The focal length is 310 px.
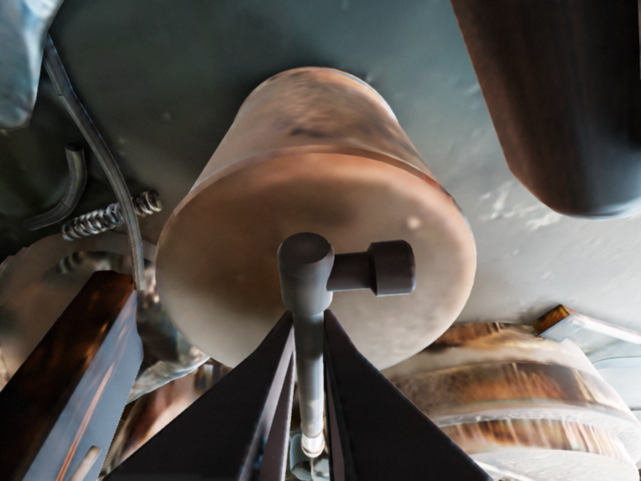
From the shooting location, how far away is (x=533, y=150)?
112mm

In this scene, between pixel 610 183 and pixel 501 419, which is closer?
pixel 610 183

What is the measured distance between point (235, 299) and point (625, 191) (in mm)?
141

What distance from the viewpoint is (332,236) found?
0.322 ft

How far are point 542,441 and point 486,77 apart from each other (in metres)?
0.333

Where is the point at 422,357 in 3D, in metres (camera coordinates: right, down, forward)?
(0.113, 0.129, 0.337)

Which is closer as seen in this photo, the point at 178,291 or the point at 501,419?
the point at 178,291

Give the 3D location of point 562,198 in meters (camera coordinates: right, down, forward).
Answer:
(0.093, -0.016, 0.118)

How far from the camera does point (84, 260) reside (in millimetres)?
230

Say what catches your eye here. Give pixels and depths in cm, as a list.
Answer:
- dark grey hose (62, 91): 18.1 cm
- small coil spring (89, 228): 23.4 cm

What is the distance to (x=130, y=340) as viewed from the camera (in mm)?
247

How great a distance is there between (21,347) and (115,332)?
0.070 metres

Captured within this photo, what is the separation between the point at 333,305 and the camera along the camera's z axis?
120 mm

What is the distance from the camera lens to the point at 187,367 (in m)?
0.280

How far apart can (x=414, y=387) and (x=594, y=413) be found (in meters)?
0.169

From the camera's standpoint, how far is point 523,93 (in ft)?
0.319

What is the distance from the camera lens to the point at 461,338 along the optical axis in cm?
34.1

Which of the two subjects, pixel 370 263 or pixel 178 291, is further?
pixel 178 291
